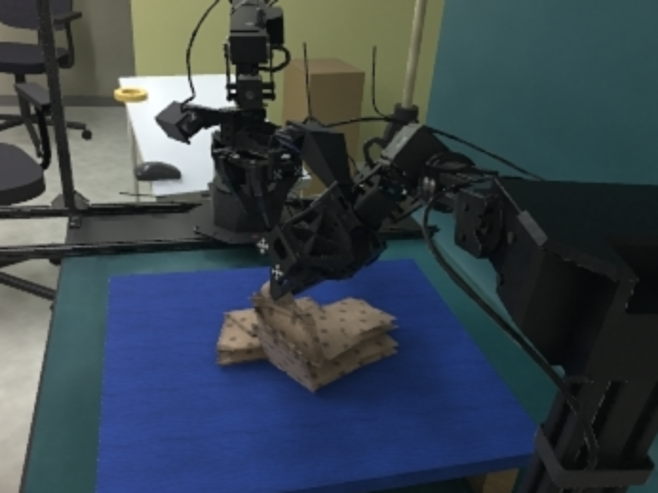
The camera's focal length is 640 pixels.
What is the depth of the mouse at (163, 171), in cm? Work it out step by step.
True span ≈ 10.1 cm
Endpoints: (135, 171), (180, 171)
Span in pixels = 180 − 135 = 45 px
Depth = focal length × true span ÷ span in pixels = 640 × 10.1 ÷ 45 = 143.6 cm
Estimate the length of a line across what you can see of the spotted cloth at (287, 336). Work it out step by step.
True span ≈ 21.2 cm
Endpoints: (222, 325), (389, 355)
Span in pixels = √((389 − 222)² + (355 − 325)²) = 170 px
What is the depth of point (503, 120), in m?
1.069
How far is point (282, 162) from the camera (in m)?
0.768
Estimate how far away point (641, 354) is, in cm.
24.1
